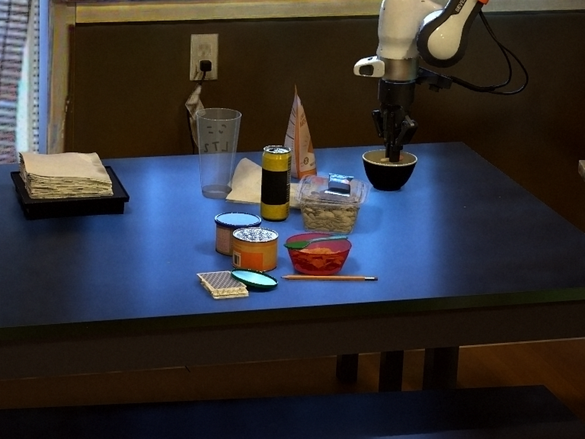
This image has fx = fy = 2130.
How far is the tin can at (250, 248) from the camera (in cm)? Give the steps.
Actual span ≈ 8.1 cm
Edge pixels: (233, 248), (277, 250)
Apparent span = √((277 − 233)² + (250 − 248)²) = 44 px
Distance = focal length × actual span / apparent span = 2130 × 8.1 / 44 = 392.1 cm
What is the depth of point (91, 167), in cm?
429.2
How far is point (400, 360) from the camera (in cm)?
505.7
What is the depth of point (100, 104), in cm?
519.7
